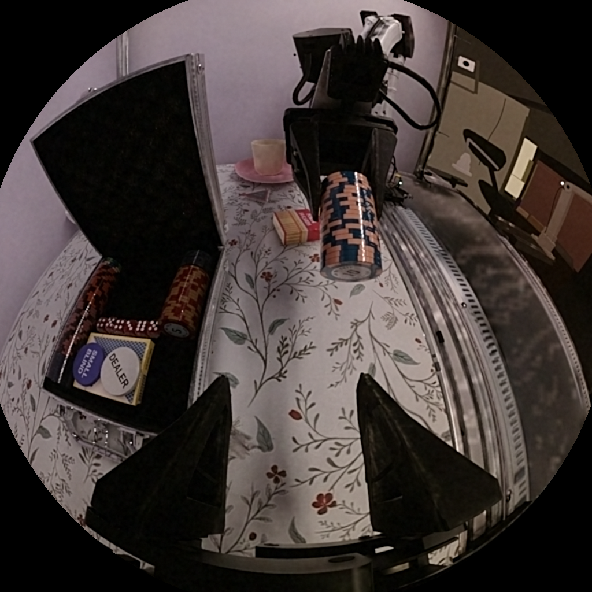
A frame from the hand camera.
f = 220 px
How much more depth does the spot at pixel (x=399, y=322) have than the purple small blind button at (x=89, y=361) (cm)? 9.5
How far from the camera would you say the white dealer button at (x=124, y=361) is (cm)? 14.4
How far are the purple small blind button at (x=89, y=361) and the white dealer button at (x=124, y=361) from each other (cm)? 4.9
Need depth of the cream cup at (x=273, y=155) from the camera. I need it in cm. 44.4
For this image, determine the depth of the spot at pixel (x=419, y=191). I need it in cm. 53.3
